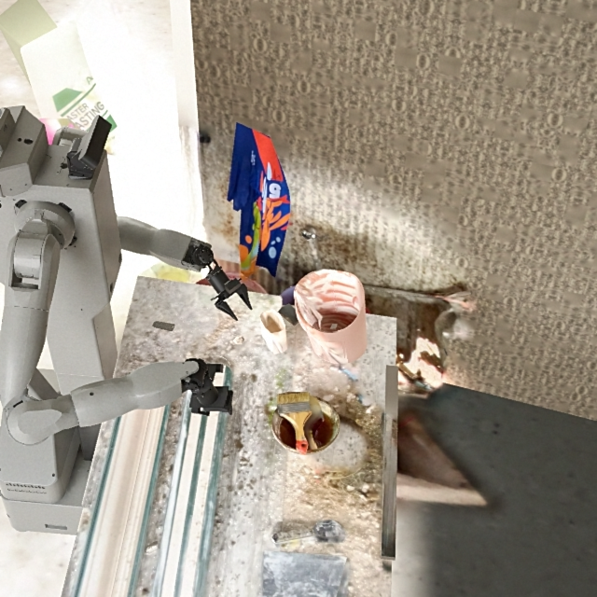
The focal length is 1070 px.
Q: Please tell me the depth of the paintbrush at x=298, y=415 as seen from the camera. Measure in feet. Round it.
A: 10 ft from the camera.
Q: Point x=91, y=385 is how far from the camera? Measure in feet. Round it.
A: Estimated at 9 ft.
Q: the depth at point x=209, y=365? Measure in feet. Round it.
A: Somewhere near 10 ft.
